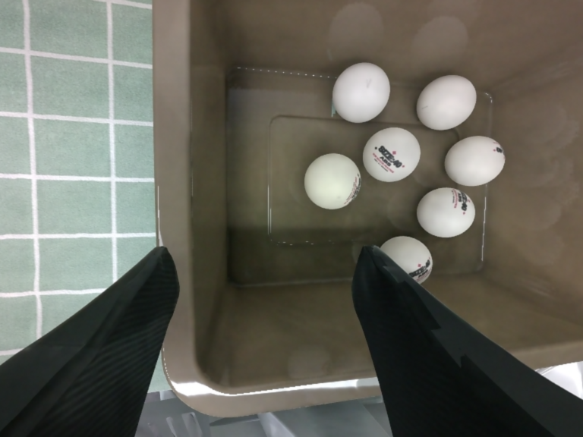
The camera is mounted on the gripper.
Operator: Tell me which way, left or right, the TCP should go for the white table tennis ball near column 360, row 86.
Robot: right
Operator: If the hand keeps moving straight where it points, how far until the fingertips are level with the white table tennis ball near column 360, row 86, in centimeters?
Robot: 13.2 centimeters
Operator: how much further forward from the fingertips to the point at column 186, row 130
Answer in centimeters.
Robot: 4.6 centimeters
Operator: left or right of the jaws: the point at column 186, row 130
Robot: left
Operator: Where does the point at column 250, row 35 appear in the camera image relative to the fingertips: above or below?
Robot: above
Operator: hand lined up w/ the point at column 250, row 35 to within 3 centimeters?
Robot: no
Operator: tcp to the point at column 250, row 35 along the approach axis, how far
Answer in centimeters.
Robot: 13.8 centimeters
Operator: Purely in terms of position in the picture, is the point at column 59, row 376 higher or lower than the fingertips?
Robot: lower
